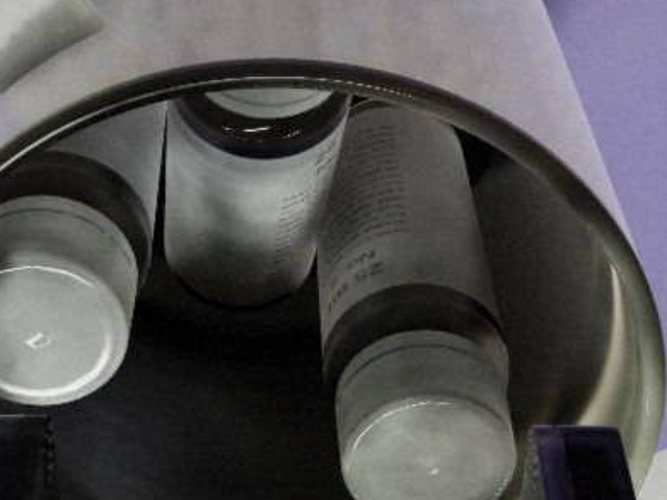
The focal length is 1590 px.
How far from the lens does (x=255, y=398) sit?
0.238m

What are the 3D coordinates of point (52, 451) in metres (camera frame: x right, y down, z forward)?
(-0.023, 0.016, 0.128)

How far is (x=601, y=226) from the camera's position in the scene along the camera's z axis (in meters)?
0.158

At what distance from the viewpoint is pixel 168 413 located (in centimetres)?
23.0

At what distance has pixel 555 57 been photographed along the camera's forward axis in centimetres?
19.1

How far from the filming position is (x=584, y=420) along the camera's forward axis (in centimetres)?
19.2

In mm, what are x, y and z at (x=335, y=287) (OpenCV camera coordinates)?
(0, 5, 213)

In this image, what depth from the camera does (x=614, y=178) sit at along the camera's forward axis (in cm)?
27.1

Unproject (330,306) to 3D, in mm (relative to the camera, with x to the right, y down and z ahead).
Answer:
(0, 8, 212)

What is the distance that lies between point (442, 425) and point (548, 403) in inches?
0.79

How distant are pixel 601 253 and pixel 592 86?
7.8 centimetres

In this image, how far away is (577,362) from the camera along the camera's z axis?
0.651 feet

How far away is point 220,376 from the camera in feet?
0.791

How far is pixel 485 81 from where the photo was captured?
0.159 m
